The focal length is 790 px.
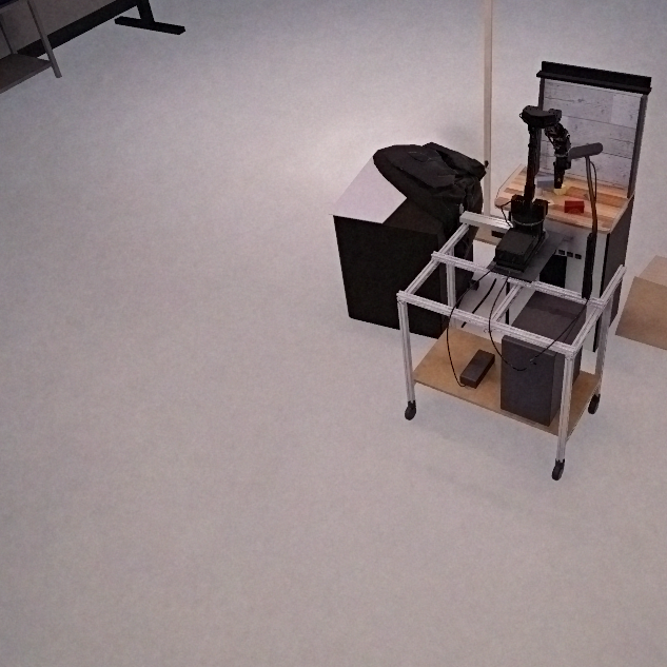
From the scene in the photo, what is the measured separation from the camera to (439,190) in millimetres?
2709

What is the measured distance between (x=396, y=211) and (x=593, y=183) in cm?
66.8

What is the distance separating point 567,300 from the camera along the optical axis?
2302 mm

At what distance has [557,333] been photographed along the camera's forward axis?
2.209 meters

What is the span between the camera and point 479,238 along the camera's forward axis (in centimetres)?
332.6

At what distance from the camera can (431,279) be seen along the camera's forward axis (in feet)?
9.012

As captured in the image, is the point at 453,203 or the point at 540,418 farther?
the point at 453,203

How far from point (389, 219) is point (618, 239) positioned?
29.89 inches

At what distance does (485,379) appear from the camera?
8.278ft

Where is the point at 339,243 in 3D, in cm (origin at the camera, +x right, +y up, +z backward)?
(2.3, 32.3, -283.9)

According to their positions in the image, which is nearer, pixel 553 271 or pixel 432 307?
pixel 432 307

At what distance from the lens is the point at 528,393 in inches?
90.65

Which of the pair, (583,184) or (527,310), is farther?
(583,184)

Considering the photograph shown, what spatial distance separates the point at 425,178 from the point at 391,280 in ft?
1.256

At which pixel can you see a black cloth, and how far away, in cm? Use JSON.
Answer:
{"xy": [436, 188], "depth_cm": 273.2}

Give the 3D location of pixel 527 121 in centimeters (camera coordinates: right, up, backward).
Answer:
(53.9, 58.9, -216.2)

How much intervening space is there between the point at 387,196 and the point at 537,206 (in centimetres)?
67.5

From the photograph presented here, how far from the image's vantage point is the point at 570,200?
2.504 metres
